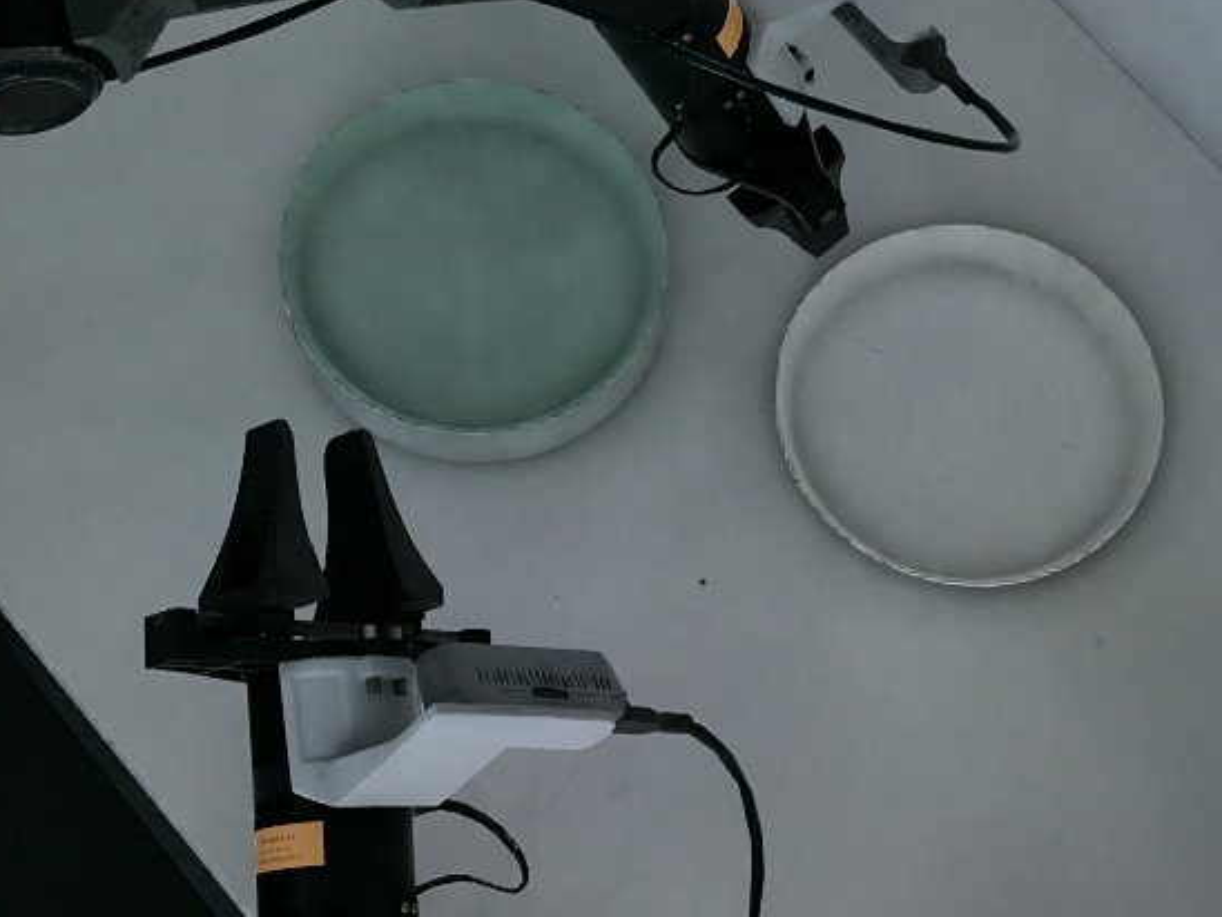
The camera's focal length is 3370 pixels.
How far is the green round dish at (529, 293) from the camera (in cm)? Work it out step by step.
Real size ≈ 18.4 cm
Opposite edges: (285, 209), (659, 303)
Apparent size = sqrt((659 - 285)^2 + (303 - 209)^2) = 386 px
Distance = focal length * real size / apparent size = 3370 * 18.4 / 386 = 160.6 cm
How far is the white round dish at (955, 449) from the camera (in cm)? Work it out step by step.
Real size ≈ 18.4 cm
Opposite edges: (831, 269), (1104, 541)
Apparent size = sqrt((1104 - 831)^2 + (541 - 269)^2) = 385 px
Distance = focal length * real size / apparent size = 3370 * 18.4 / 385 = 161.1 cm
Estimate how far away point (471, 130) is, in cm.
164.2
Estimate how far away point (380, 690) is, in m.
1.192
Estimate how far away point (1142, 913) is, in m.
1.528
